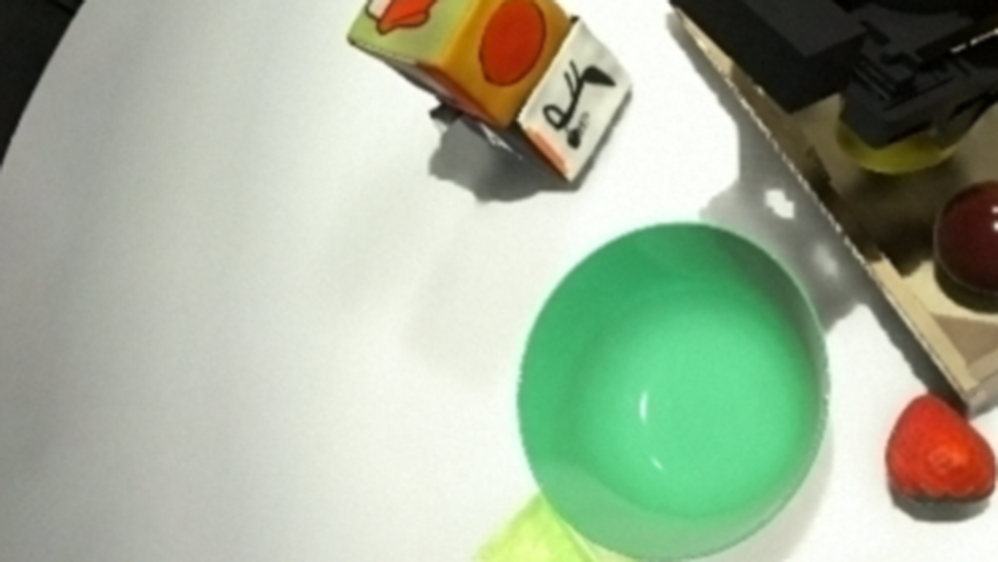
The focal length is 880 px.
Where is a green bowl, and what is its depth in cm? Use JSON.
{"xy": [663, 447], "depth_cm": 47.4}
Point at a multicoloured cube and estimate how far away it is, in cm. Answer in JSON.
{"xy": [455, 20], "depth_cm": 45.2}
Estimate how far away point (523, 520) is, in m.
0.444
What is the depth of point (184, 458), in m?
0.636
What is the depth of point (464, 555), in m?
0.508
